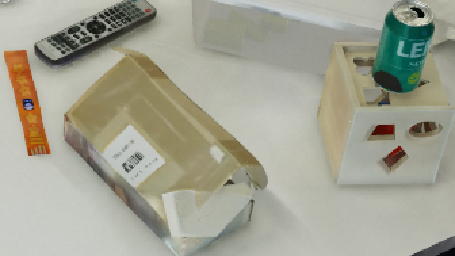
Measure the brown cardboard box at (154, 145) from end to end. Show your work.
True size ≈ 27.6 cm
Opposite edges: (93, 84), (238, 228)
Apparent size = √((238 - 93)² + (228 - 84)²) = 204 px
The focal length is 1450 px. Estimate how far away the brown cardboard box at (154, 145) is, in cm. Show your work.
Depth = focal length · true size / apparent size = 1450 · 27.6 / 204 = 196.2 cm
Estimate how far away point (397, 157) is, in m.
2.018
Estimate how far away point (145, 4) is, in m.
2.194
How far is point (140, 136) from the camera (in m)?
1.898
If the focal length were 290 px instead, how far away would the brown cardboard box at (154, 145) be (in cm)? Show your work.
Depth = focal length · true size / apparent size = 290 · 27.6 / 204 = 39.2 cm
